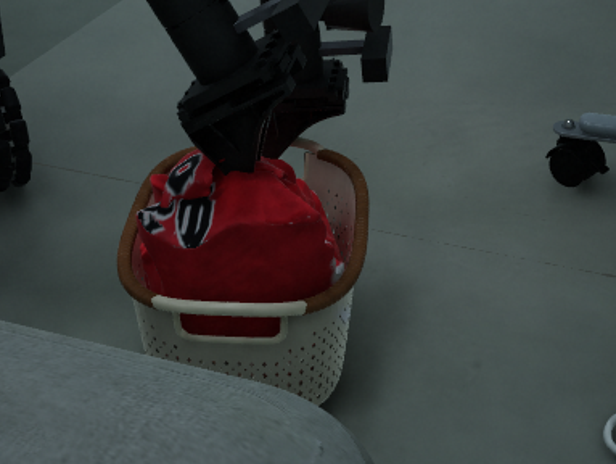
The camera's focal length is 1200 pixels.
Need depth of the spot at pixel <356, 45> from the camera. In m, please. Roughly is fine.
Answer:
1.2
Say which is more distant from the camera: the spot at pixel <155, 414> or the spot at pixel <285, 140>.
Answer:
spot at pixel <285, 140>
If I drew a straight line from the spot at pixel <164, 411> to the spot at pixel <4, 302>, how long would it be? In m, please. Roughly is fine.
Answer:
0.7
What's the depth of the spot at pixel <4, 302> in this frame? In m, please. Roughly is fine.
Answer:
1.3
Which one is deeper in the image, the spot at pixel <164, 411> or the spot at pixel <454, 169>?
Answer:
spot at pixel <454, 169>
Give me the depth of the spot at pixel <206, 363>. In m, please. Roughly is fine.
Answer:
1.1
